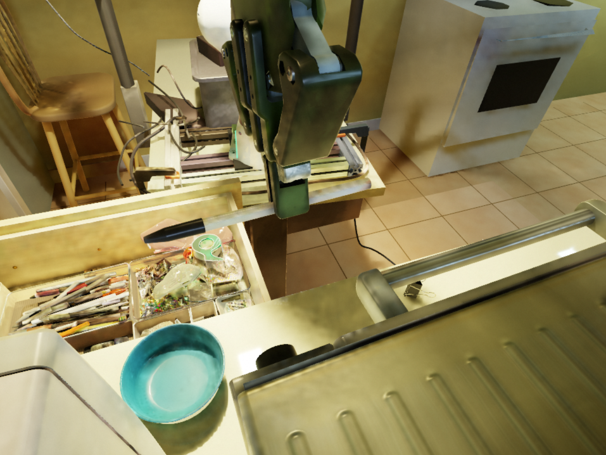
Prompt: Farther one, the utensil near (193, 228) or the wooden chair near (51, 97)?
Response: the wooden chair

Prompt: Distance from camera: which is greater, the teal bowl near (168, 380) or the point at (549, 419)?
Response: the teal bowl near (168, 380)

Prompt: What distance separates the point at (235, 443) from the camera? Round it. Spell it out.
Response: forty centimetres

